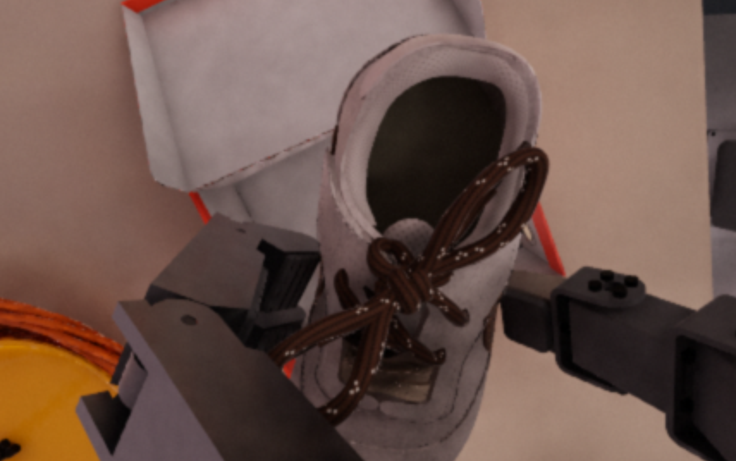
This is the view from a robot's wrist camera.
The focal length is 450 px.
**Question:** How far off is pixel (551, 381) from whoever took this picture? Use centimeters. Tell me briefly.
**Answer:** Roughly 41.5 cm from the viewpoint.

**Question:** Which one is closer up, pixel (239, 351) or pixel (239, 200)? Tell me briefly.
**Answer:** The nearer one is pixel (239, 351).

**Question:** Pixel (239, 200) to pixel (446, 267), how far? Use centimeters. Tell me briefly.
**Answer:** 30.3 cm

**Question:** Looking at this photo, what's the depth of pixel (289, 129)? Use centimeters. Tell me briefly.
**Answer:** Somewhere near 29.3 cm.

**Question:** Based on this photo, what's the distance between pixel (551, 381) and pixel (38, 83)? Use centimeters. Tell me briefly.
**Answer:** approx 50.3 cm

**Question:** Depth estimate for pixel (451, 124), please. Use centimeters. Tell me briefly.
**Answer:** About 16.0 cm.

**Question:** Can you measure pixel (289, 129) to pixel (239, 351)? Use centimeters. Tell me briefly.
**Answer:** approx 23.0 cm

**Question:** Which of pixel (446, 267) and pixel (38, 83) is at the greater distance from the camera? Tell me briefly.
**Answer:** Pixel (38, 83) is more distant.

